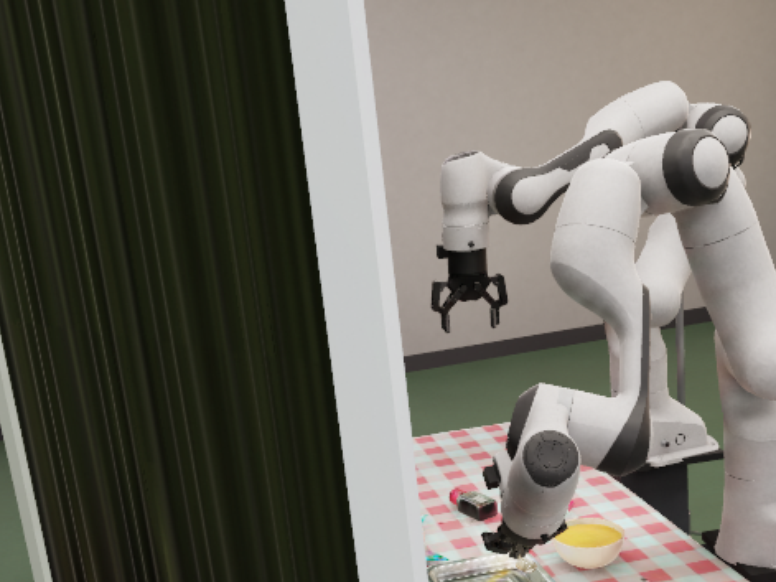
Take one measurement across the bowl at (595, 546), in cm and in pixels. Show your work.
True span ≈ 10.8 cm
Edge pixels: (553, 543), (622, 543)
Apparent span = 622 − 553 = 69 px
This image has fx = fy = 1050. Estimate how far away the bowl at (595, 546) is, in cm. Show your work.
Distance from the camera = focal length × true span ÷ apparent span = 1050 × 10.8 ÷ 69 = 164.3 cm
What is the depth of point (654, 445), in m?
2.096
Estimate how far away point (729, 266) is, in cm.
151.6
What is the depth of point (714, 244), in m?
1.513
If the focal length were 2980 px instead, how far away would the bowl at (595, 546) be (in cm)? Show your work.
Distance from the camera = focal length × true span ÷ apparent span = 2980 × 10.8 ÷ 69 = 466.4 cm
